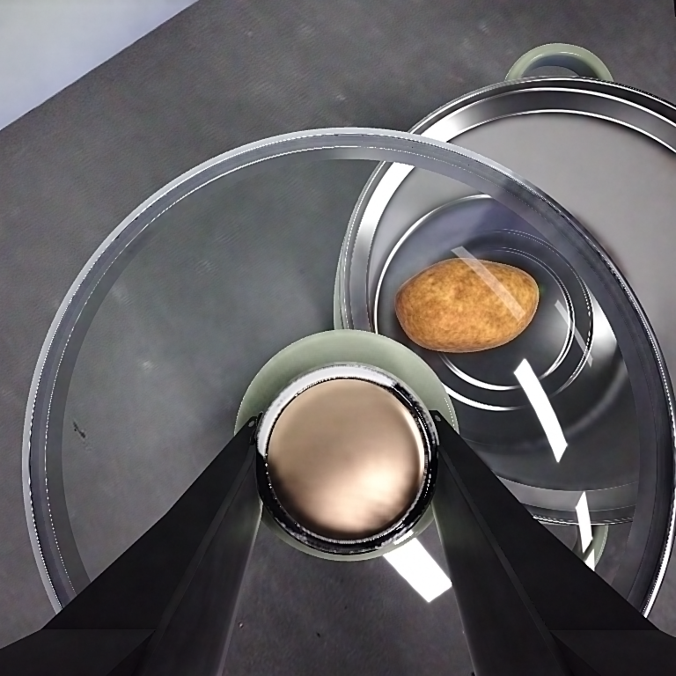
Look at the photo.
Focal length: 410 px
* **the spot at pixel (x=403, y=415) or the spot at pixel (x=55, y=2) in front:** The spot at pixel (x=403, y=415).
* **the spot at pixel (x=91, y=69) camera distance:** 15.3 inches.
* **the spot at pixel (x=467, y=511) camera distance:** 3.2 inches.
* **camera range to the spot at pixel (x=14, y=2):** 12.3 inches.
